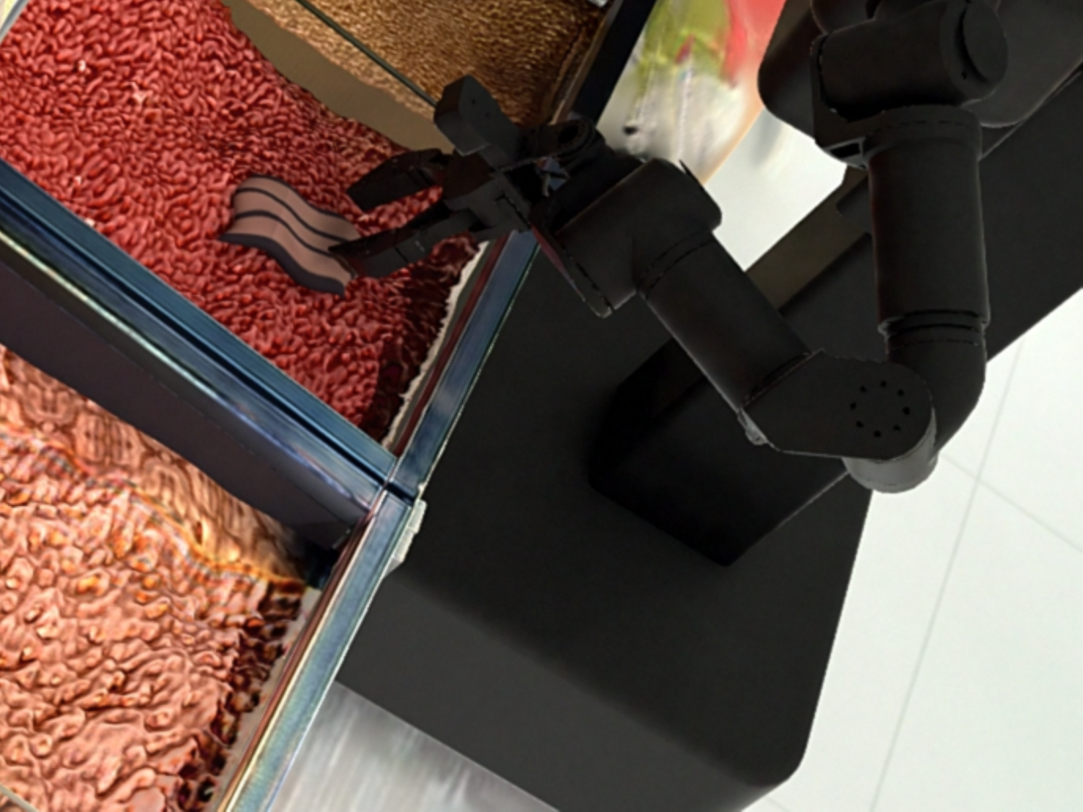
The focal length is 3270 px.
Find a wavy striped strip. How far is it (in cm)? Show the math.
Location: (273, 204)
Edge pixels: (278, 264), (312, 205)
Apparent size = √((312 − 278)² + (264 − 205)²) = 68 px
True size ≈ 6.1 cm
Distance from the camera = focal length × true size ÷ apparent size = 3270 × 6.1 ÷ 68 = 293.3 cm
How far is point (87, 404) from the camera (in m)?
2.66
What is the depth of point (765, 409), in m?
2.46
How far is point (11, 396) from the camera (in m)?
2.63
